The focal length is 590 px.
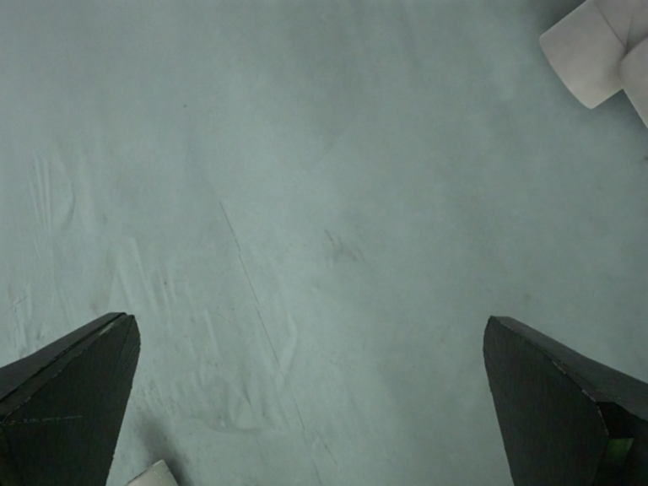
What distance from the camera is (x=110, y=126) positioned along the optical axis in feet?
1.385

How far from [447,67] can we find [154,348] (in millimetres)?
280

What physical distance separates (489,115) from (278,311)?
0.529 ft

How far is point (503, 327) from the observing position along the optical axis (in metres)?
0.138

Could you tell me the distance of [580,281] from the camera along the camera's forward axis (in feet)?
0.774

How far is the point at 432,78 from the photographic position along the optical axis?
0.872 feet

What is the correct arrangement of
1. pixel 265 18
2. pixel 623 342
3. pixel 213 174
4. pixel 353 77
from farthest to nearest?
pixel 213 174 > pixel 265 18 > pixel 353 77 > pixel 623 342

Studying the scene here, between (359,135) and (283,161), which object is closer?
(359,135)

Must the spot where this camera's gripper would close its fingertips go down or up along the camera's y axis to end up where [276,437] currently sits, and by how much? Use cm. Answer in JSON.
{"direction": "down", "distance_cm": 10.0}

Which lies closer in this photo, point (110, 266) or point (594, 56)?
point (594, 56)

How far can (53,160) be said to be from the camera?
0.475m

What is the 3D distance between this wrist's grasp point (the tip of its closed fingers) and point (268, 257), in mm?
198

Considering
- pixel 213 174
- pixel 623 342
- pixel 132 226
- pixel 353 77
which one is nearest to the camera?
pixel 623 342

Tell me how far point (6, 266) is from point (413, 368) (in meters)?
0.429

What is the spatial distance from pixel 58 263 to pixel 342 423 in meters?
0.296

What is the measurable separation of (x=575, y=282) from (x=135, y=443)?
1.145 ft

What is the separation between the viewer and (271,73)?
324 mm

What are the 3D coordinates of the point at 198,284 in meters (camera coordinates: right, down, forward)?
(-0.081, 0.027, 0.381)

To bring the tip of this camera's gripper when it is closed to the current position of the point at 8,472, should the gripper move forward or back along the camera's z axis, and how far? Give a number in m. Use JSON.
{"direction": "back", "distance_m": 0.054}

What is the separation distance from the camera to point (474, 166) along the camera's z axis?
0.846 feet

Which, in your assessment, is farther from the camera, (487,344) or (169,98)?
(169,98)

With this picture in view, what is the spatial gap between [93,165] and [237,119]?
0.515 ft

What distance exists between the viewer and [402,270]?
0.939 ft

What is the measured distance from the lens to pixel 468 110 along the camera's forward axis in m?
0.257

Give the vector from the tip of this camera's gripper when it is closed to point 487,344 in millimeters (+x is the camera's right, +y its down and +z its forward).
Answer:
(45, 10, 7)

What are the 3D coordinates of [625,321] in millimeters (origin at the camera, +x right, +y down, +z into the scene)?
(116, 30, 227)

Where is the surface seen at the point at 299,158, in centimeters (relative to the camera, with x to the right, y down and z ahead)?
(-1.3, -4.6, 31.8)
